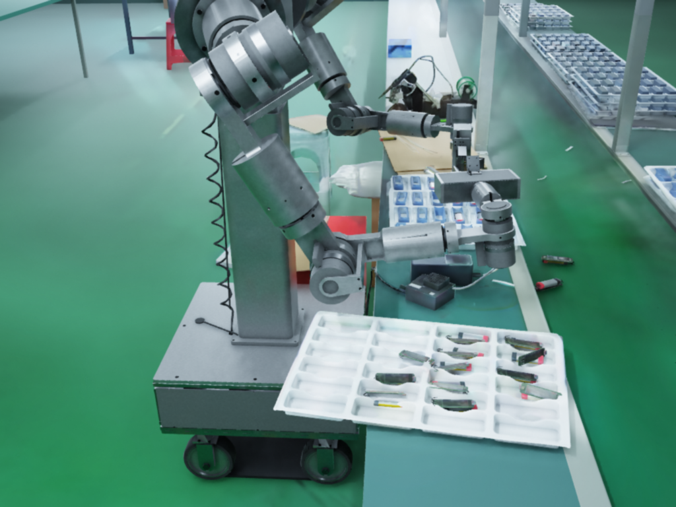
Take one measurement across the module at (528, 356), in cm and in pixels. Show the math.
Real span ≈ 5.8 cm
Edge pixels: (511, 359), (544, 355)
Span in the image = √((544 − 511)² + (359 − 355)²) = 33 px
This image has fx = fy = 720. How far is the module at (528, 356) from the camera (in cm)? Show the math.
Distance from the camera = focal length × real span ÷ span in the image = 720 × 5.8 ÷ 33 = 126.5 cm
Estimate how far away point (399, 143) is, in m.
2.382
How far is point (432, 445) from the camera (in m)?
1.104
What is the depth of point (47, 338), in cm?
275.2
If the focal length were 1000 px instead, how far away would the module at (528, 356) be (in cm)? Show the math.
Distance from the camera = focal length × real span ÷ span in the image = 1000 × 5.8 ÷ 33 = 175.8 cm
